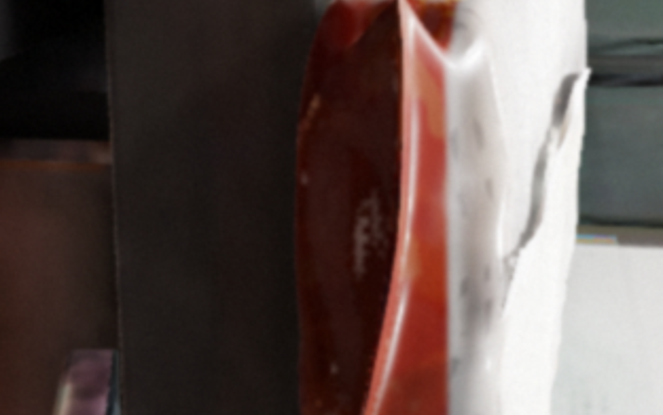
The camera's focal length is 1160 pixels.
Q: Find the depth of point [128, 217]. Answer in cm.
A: It's roughly 21.0 cm from the lens.
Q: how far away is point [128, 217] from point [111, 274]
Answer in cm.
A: I'd say 3.0 cm.
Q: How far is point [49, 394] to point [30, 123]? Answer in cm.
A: Close to 5.9 cm.
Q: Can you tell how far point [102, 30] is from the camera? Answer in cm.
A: The camera is 33.9 cm from point [102, 30].
